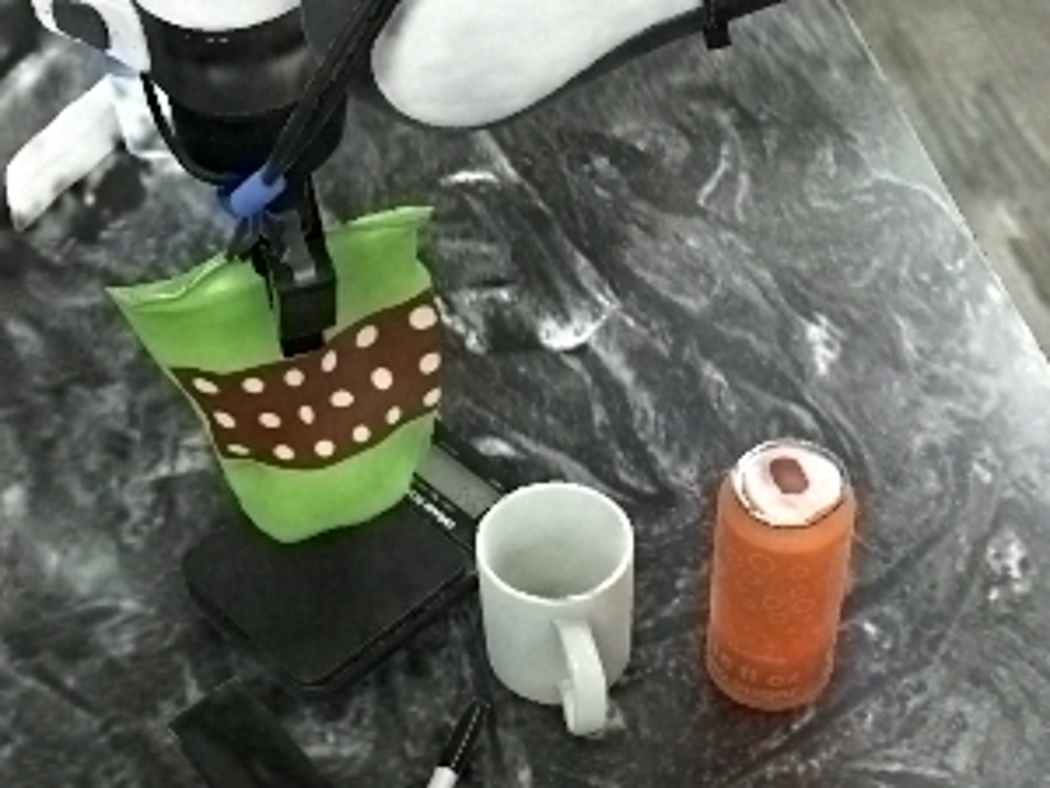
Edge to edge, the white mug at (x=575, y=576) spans 3.0 inches.
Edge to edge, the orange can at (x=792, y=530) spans 2.4 inches.
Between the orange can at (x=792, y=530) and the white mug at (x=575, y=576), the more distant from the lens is the white mug.
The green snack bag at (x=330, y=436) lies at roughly 35.6 inches from the camera.
